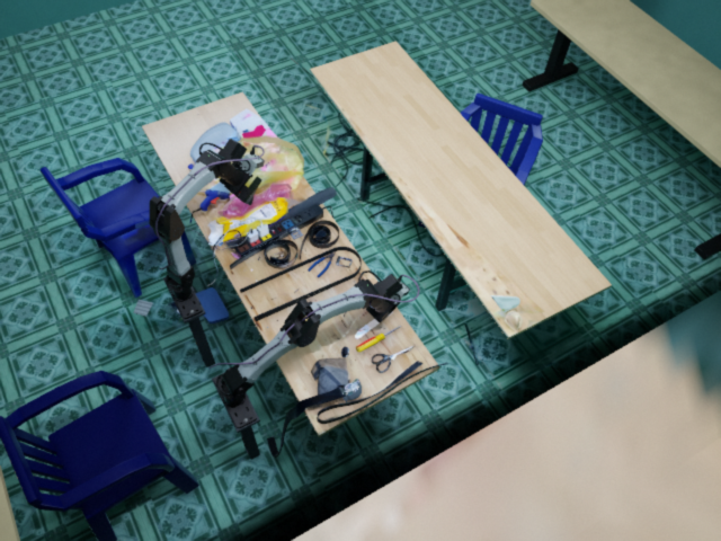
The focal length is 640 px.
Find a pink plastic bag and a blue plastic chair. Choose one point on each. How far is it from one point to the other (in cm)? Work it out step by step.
Pink plastic bag: at (273, 192), depth ≈ 244.1 cm
Blue plastic chair: at (96, 468), depth ≈ 226.2 cm
Offset across the image ≈ 117.1 cm
Depth offset = 244.1 − 226.2 = 17.9 cm
Distance = √(offset across the image² + depth offset²) = √(117.1² + 17.9²) = 118.5 cm
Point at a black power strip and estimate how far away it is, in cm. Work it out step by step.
Pixel: (297, 219)
Edge pixels: (236, 252), (322, 209)
Size in pixels = √((322 − 236)² + (252 − 209)²) = 96 px
Actual size ≈ 38.0 cm
Depth = focal length × actual size ÷ size in pixels = 640 × 38.0 ÷ 96 = 253.3 cm
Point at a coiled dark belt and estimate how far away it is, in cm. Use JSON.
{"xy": [312, 240], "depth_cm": 245.8}
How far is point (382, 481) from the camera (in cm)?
251.2
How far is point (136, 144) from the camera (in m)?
3.489
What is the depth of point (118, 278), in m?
3.002
